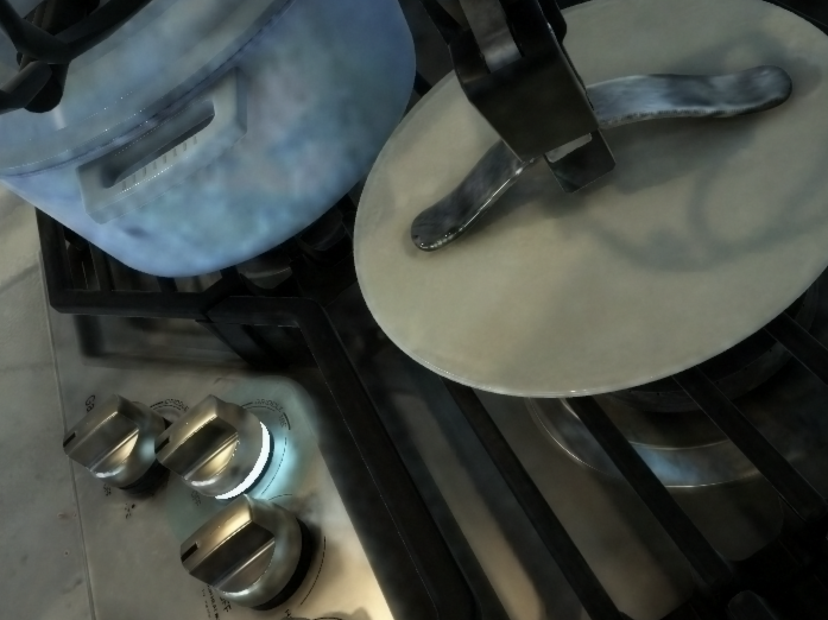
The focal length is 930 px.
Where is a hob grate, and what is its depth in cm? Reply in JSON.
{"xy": [795, 501], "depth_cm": 28.2}
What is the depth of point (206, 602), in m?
0.409
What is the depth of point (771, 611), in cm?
28.2
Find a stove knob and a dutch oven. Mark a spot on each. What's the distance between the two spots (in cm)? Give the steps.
Stove knob: pixel (232, 564), depth ~ 37.7 cm
Dutch oven: pixel (198, 156), depth ~ 36.9 cm
Difference across the image ~ 16.4 cm
Depth difference = 37.7 - 36.9 = 0.8 cm
Total distance = sqrt(difference across the image**2 + depth difference**2) = sqrt(16.4**2 + 0.8**2) = 16.4 cm
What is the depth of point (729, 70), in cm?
35.8
